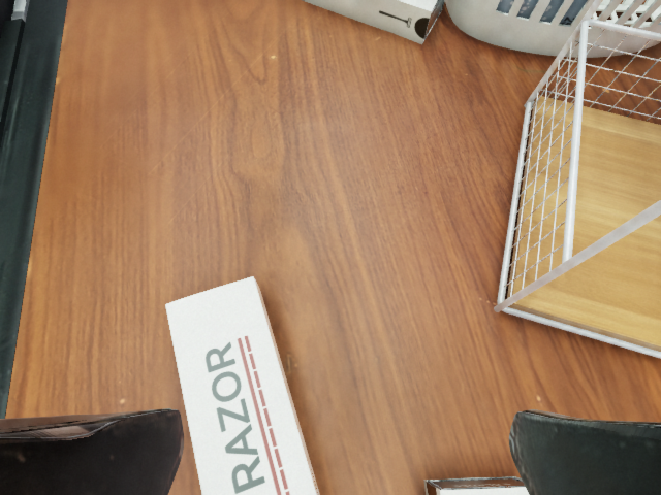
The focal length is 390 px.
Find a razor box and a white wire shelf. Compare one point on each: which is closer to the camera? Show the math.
Razor box: pixel (262, 436), depth ≈ 21.3 cm
White wire shelf: pixel (597, 248), depth ≈ 17.8 cm
Comparison: 17.8 < 21.3
Closer: white wire shelf
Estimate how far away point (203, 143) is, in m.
0.329
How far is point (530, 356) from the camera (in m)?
0.267
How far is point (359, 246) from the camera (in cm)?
29.6
